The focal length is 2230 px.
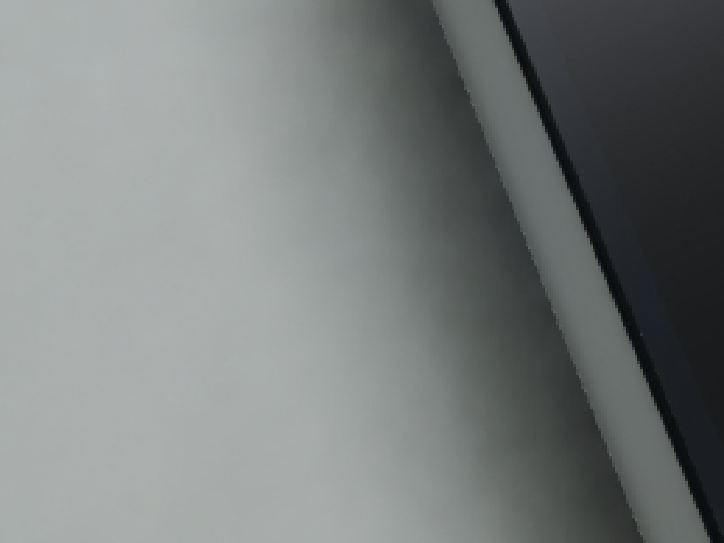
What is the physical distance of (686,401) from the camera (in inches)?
4.54

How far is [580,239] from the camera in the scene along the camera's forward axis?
0.122 metres

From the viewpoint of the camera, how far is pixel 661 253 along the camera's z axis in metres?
0.118

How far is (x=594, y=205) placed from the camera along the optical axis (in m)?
0.119

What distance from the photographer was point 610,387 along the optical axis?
0.129 m

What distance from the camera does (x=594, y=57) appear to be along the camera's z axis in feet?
0.401
